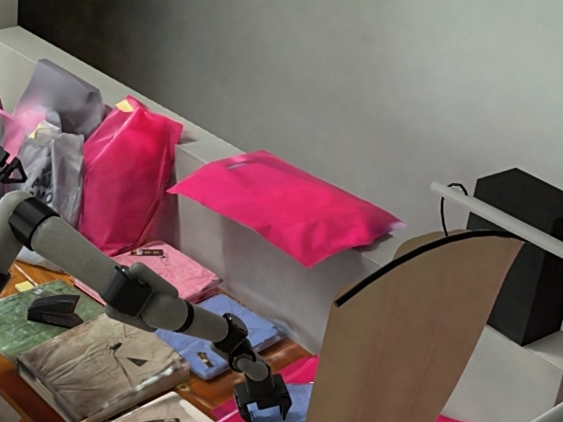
- Please verify whether the lens is less than 6 meters from the filled bright pink bag near (125,141). Reply YES or NO.
- YES.
- Please give distance of the filled bright pink bag near (125,141) from pixel (188,313). (in m) Roughly is fine.
- distance from the filled bright pink bag near (125,141) to pixel (188,313) is roughly 0.9 meters
- is the camera less than 1.3 meters away from the black stapler near (59,316)
Reply YES or NO.
- NO.
- If I'm looking through this camera, how far away is the large pink bag near (306,207) in m? Roughly is fine.
- The estimated depth of the large pink bag near (306,207) from the camera is 2.6 meters.
